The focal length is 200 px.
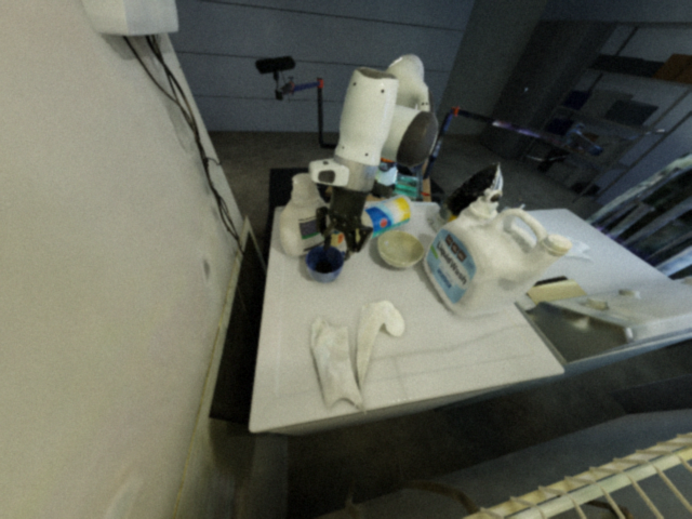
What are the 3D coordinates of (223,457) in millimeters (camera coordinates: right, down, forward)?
(-270, 436, 450)

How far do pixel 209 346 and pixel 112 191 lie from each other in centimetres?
33.3

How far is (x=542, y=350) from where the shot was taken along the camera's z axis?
1.603 ft

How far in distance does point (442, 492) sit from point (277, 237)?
2.471ft

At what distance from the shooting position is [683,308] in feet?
1.683

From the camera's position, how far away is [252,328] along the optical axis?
0.721 m

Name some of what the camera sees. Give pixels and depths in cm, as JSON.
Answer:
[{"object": "large white jug", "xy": [482, 278], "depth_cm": 43.2}, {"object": "bowl", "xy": [395, 254], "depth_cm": 66.2}, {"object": "off-white cloth", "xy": [330, 343], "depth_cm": 44.3}, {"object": "crumpled white cloth", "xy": [373, 323], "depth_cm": 46.1}, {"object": "blue cup", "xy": [310, 258], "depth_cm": 59.8}]

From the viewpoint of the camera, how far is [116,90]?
0.923 ft

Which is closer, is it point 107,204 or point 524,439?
point 107,204

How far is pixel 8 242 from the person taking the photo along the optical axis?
16.7 centimetres

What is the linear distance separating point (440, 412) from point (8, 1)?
71.06 inches

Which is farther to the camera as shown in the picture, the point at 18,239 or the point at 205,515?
the point at 205,515

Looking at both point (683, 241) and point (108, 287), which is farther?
point (683, 241)

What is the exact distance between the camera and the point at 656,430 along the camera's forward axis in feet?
2.937

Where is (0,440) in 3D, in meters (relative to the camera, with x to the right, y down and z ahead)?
(-0.259, 0.136, 0.154)

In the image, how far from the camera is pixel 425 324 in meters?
0.513

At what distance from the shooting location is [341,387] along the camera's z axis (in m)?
0.387

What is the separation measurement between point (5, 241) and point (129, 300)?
12.4cm
